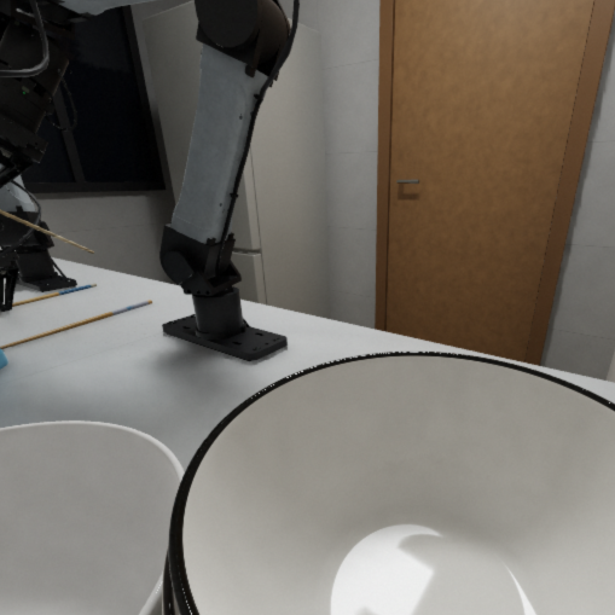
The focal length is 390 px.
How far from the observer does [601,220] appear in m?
1.555

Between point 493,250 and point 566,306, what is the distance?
42.9 centimetres

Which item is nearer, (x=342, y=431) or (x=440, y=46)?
(x=342, y=431)

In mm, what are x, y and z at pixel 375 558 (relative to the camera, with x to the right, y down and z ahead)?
(27, 100, 141)

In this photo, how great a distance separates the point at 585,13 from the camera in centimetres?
146.4

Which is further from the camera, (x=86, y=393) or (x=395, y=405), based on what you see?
(x=86, y=393)

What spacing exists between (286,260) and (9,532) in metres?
2.054

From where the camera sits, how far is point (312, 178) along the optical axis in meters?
2.302

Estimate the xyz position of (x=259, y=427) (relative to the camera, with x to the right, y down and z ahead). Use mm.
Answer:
(-17, 45, 143)

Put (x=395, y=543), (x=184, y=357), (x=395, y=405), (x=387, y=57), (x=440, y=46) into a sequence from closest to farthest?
(x=395, y=543), (x=395, y=405), (x=184, y=357), (x=440, y=46), (x=387, y=57)

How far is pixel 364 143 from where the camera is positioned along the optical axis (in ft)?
7.281

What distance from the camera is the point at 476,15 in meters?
1.709

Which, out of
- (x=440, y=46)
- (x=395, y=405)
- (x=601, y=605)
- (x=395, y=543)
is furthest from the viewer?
(x=440, y=46)

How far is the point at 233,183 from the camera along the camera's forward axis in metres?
0.512

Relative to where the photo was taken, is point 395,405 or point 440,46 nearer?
point 395,405

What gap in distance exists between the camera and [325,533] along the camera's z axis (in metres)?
0.149

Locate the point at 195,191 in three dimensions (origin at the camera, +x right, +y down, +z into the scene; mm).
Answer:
(-126, -131, 506)

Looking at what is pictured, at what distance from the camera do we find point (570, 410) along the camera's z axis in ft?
0.432

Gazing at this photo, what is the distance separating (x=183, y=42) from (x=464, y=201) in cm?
144.5

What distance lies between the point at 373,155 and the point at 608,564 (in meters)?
2.288

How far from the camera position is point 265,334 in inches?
22.21

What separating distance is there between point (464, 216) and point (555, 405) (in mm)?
1958

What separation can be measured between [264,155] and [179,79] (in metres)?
0.503
